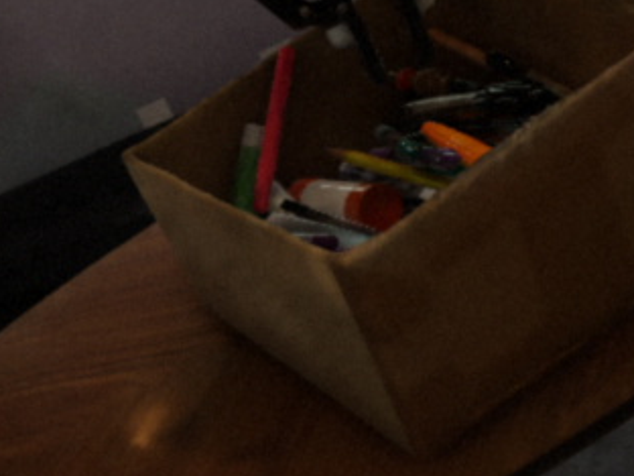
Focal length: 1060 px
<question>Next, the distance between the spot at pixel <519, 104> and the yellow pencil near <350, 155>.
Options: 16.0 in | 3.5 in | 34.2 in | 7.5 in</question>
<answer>3.5 in</answer>
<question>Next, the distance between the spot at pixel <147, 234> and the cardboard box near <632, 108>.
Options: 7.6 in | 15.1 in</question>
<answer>15.1 in</answer>
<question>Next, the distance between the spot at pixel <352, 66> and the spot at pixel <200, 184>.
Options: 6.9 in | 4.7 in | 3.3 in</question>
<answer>4.7 in</answer>
